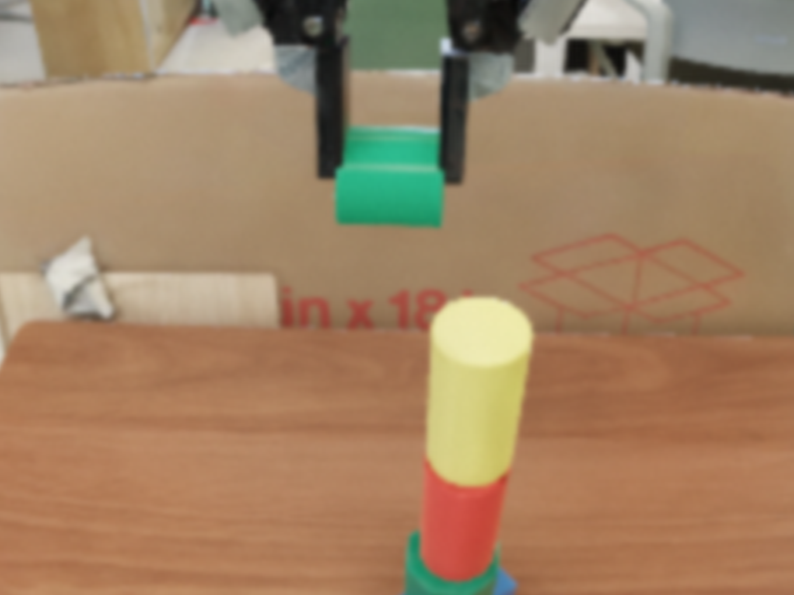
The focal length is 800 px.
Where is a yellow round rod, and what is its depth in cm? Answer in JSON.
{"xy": [484, 397], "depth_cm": 23.4}
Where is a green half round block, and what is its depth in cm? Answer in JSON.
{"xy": [393, 166], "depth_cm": 21.9}
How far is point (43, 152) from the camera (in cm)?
51.5
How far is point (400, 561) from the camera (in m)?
0.402
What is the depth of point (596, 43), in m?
1.767
